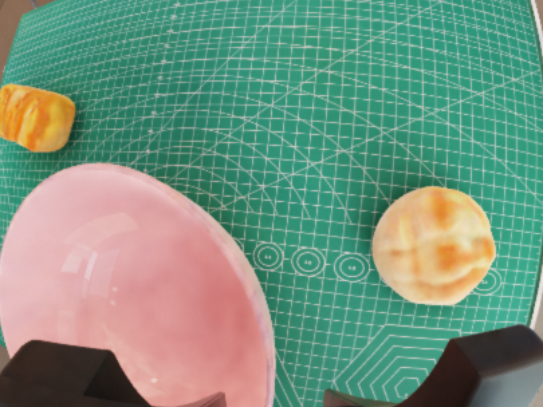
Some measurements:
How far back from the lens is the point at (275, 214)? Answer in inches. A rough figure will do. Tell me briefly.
Roughly 9 in.
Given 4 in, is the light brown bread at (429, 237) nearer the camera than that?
Nope.
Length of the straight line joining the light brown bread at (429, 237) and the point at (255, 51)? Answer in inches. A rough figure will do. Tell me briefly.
Close to 7 in.
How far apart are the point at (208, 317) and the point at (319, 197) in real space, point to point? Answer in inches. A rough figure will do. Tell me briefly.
5 in
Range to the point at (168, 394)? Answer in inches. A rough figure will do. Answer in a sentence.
The depth is 9 in.
